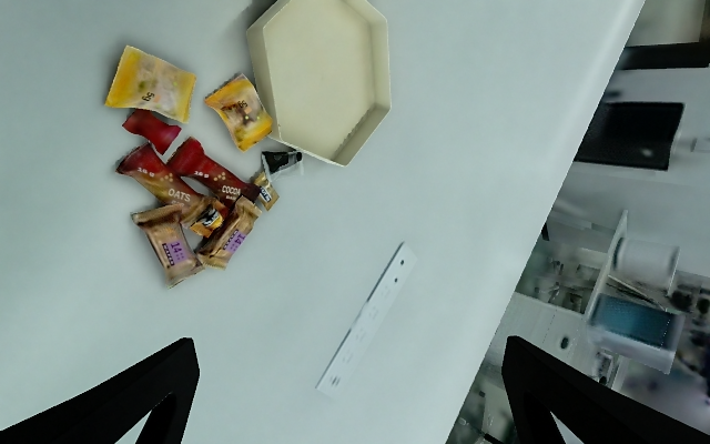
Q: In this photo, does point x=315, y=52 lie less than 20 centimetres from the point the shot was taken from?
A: No.
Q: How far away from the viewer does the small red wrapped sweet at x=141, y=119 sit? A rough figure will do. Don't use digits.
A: Thirty-six centimetres.
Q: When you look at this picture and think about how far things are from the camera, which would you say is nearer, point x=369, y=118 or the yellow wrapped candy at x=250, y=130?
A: The yellow wrapped candy at x=250, y=130.
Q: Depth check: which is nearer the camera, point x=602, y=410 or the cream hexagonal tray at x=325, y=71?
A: Point x=602, y=410.
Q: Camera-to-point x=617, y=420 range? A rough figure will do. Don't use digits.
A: Seven centimetres.
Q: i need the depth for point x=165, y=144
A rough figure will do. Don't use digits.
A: Thirty-seven centimetres.
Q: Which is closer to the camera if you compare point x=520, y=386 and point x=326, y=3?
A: Point x=520, y=386.
